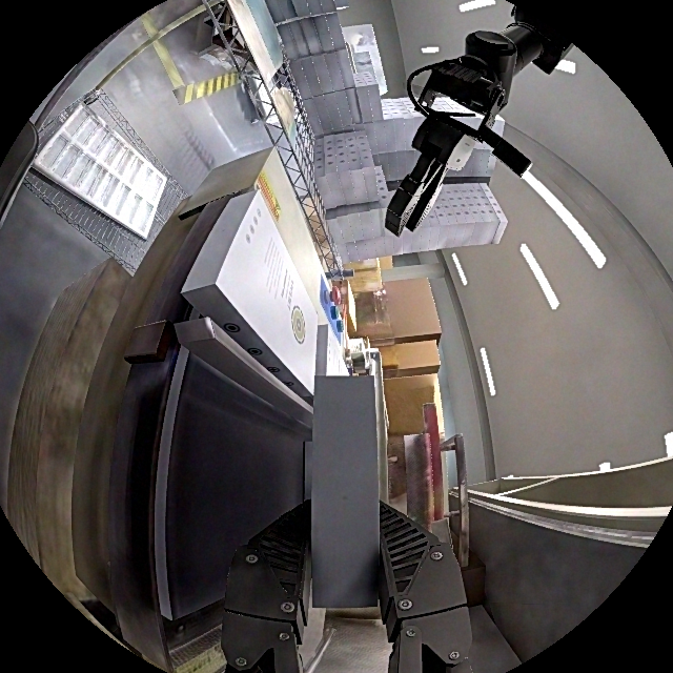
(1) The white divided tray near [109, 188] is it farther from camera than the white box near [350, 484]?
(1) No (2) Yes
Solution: (2) Yes
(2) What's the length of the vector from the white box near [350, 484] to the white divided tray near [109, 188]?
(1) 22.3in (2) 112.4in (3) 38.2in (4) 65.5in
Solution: (3) 38.2in
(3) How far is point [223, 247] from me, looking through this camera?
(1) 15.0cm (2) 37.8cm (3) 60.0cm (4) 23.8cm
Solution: (1) 15.0cm
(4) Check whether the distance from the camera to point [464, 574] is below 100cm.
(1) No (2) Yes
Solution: (2) Yes
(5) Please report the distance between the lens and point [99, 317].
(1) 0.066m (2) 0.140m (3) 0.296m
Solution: (3) 0.296m
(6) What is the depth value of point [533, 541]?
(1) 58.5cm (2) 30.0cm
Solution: (2) 30.0cm
